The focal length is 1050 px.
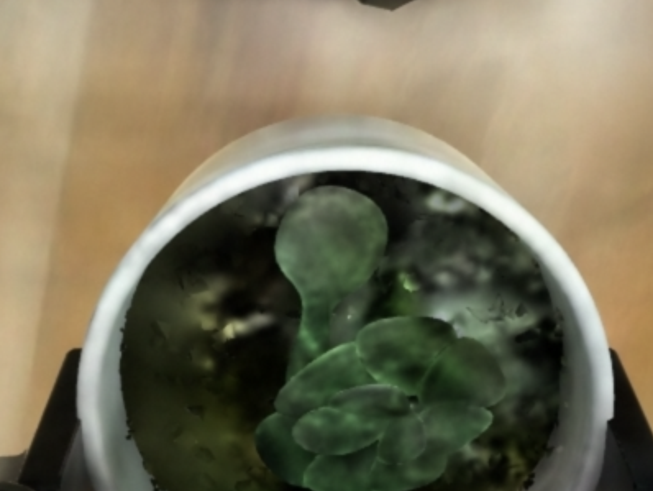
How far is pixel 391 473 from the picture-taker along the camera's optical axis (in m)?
0.164

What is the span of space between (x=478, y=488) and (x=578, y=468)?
2.4cm

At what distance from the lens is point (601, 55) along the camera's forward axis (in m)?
0.271

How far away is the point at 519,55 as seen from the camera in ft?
0.888

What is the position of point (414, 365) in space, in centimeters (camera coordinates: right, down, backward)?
(1.4, 1.9, -16.3)

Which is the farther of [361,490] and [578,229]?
[578,229]

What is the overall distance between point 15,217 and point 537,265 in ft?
0.527

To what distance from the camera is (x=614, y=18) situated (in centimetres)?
26.9

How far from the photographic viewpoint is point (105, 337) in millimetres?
151

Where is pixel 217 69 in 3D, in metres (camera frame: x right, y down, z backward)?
(-0.028, -0.045, -0.270)

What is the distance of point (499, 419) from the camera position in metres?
0.175

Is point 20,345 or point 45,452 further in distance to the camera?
point 20,345

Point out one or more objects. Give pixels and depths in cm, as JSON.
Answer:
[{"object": "white potted succulent", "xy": [297, 373], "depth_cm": 16.2}]

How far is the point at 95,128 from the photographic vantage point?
272 mm

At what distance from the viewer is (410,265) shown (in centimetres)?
16.8

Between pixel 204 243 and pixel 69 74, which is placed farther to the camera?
pixel 69 74

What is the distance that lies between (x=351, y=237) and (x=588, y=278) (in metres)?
0.140

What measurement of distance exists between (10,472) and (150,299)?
0.036m
